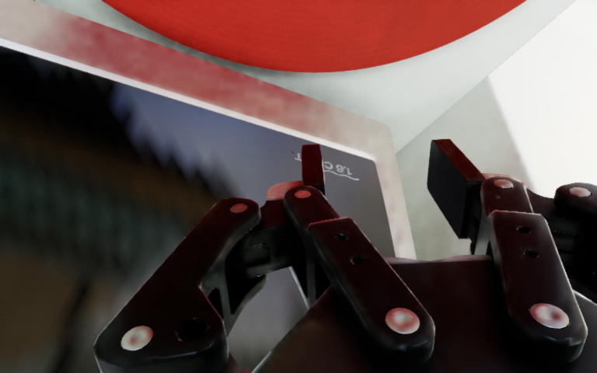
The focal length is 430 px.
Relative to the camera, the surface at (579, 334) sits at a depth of 2.8in.
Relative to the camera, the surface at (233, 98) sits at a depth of 10.9in.
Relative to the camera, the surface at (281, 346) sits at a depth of 3.2in.
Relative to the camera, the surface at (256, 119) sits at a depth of 10.9in.
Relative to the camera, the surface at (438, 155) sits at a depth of 6.2in.
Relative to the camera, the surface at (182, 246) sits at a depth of 4.1in.
